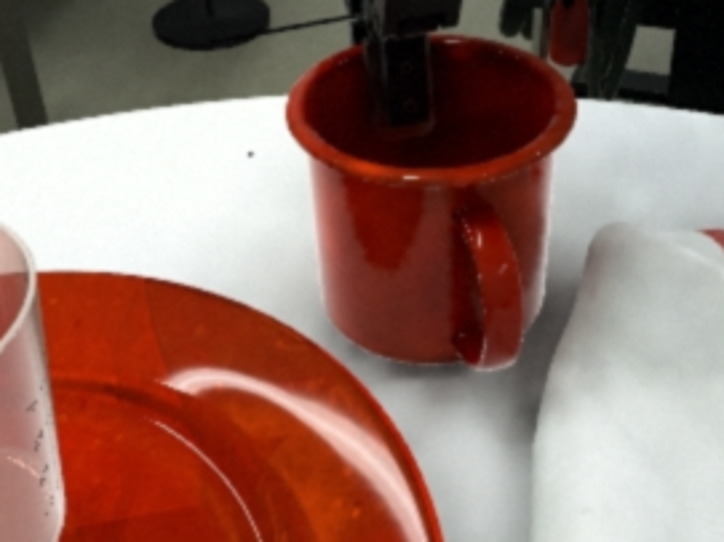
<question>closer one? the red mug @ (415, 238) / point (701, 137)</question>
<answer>The red mug @ (415, 238).</answer>
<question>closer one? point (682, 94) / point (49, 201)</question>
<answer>Point (49, 201).</answer>
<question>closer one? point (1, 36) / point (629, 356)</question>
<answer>Point (629, 356).</answer>
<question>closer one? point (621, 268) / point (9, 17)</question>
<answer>Point (621, 268).</answer>
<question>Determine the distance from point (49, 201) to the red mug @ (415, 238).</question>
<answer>0.191 metres.</answer>
